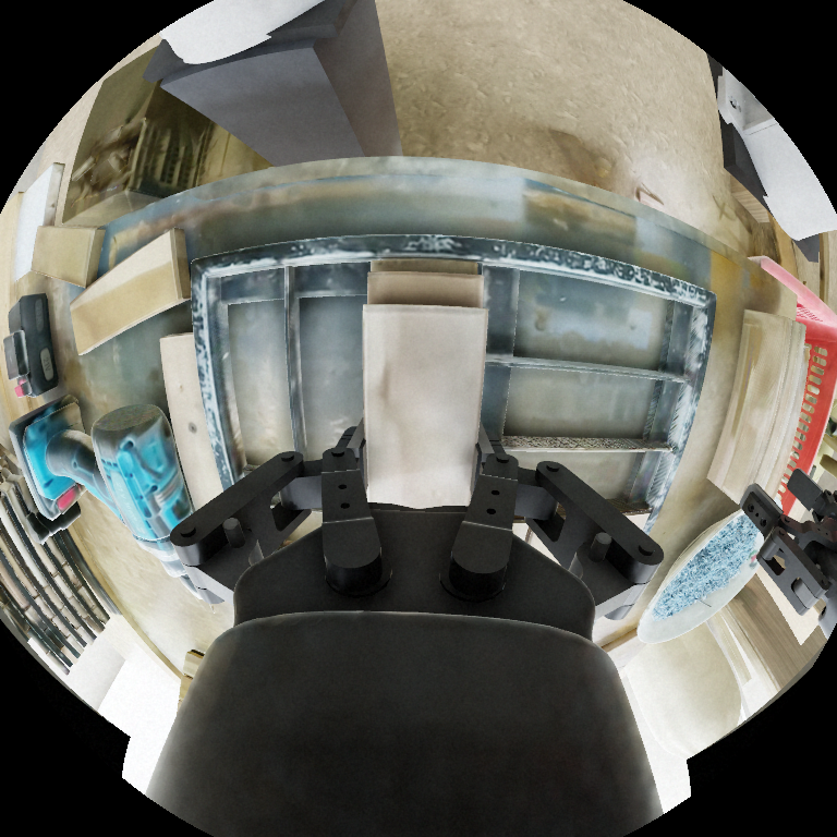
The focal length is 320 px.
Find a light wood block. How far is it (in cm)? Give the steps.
Position in the image: (446, 344)
Endpoints: (363, 406), (480, 406)
Apparent size = 480 − 363 = 117 px
Real size ≈ 4.6 cm
Depth = focal length × real size / apparent size = 320 × 4.6 / 117 = 12.6 cm
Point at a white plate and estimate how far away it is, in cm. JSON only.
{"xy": [659, 628], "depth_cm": 24.3}
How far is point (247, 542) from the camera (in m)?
0.077
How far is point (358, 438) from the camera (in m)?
0.131
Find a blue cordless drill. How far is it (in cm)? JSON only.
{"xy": [133, 434], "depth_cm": 13.8}
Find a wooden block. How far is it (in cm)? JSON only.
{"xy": [734, 482], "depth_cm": 16.4}
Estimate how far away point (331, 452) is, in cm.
11.3
